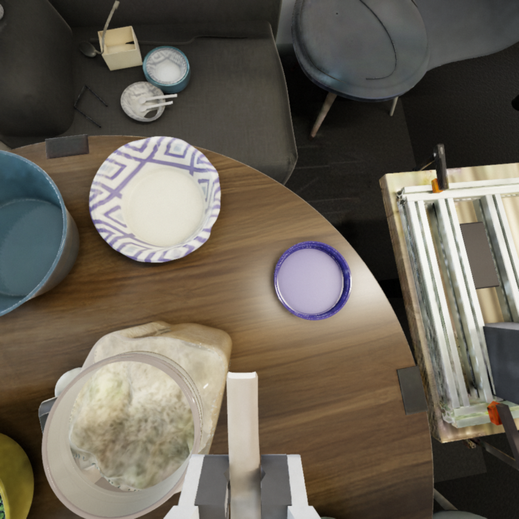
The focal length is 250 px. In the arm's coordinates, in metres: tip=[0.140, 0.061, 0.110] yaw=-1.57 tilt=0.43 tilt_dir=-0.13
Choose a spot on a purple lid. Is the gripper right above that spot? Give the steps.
Purple lid: at (327, 274)
Where the gripper would land: (244, 352)
Gap right in the image ≈ 0.103 m
Gap up in the image ≈ 0.094 m
Image right, in the arm's axes = (cos(yaw), sin(yaw)) = (cos(-1.57), sin(-1.57)) = (0.001, -1.000)
Image up, in the arm's axes = (-sin(yaw), cos(yaw)) = (1.000, 0.001)
Move = gap right × image right + gap up × image up = 0.103 × (0.001, -1.000) + 0.094 × (1.000, 0.001) = (0.094, -0.103) m
Goal = tip + move = (0.140, 0.061) + (0.094, -0.103) = (0.234, -0.042) m
Distance to move = √(0.094² + (-0.103)²) = 0.139 m
Lined up (within 0.02 m)? 0.139 ≥ 0.02, so no
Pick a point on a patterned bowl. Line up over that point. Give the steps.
Patterned bowl: at (151, 199)
Where the gripper would land: (244, 352)
Gap right in the image ≈ -0.122 m
Gap up in the image ≈ 0.189 m
Image right, in the arm's axes = (cos(yaw), sin(yaw)) = (cos(-1.57), sin(-1.57)) = (0.001, -1.000)
Image up, in the arm's axes = (-sin(yaw), cos(yaw)) = (1.000, 0.001)
Move = gap right × image right + gap up × image up = -0.122 × (0.001, -1.000) + 0.189 × (1.000, 0.001) = (0.189, 0.122) m
Goal = tip + move = (0.140, 0.061) + (0.189, 0.122) = (0.329, 0.183) m
Distance to move = √(0.189² + 0.122²) = 0.225 m
Lined up before the move (within 0.02 m)? 0.225 ≥ 0.02, so no
